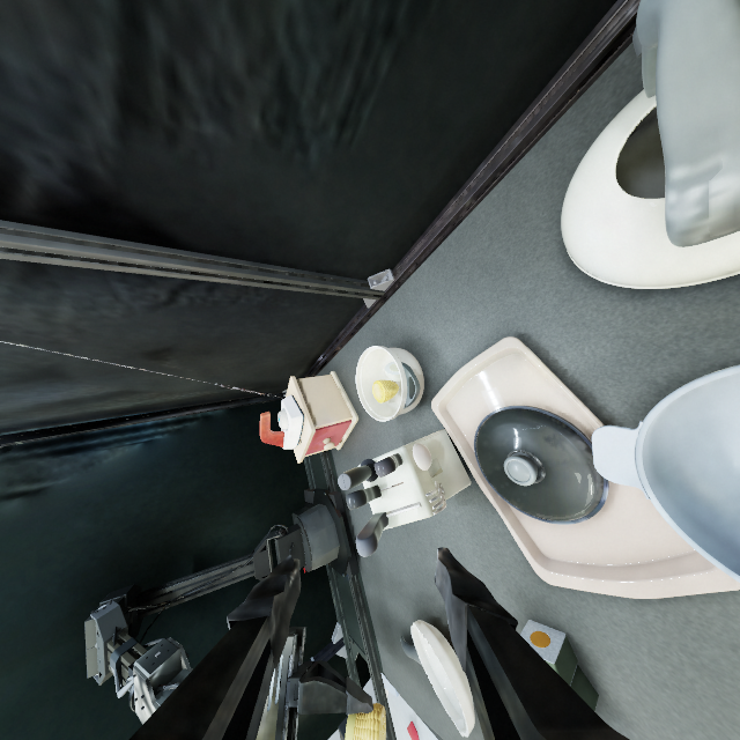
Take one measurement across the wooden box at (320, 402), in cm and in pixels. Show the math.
True size: about 17.1 cm
Edges: (317, 376), (328, 449)
Size in pixels = sqrt((328 - 317)^2 + (449 - 376)^2) = 74 px
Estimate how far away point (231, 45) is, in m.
0.13
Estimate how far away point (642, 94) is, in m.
0.13
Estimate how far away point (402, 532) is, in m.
0.42
